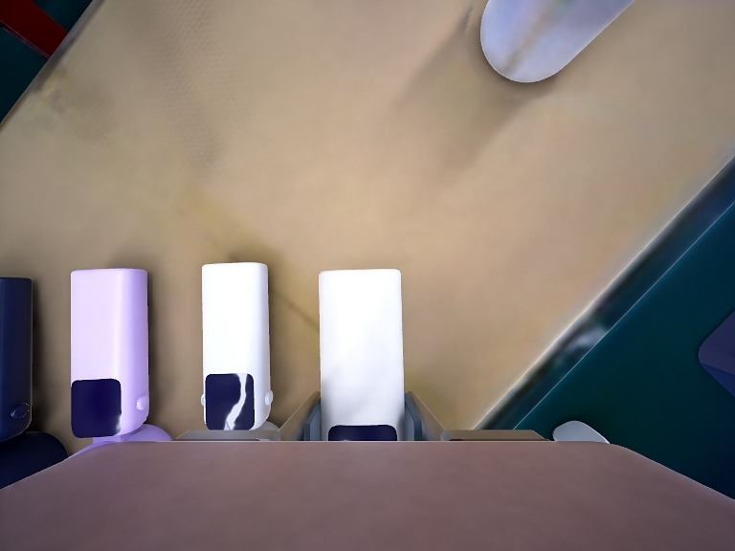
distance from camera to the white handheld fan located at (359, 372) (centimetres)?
12.7 cm.
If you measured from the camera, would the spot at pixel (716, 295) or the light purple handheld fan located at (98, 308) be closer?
The light purple handheld fan located at (98, 308).
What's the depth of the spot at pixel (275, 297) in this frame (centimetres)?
20.9 cm.
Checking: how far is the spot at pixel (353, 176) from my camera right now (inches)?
8.0 in.
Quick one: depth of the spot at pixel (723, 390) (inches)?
8.6 in.
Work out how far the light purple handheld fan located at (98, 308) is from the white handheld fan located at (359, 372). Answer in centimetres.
17.0 cm.
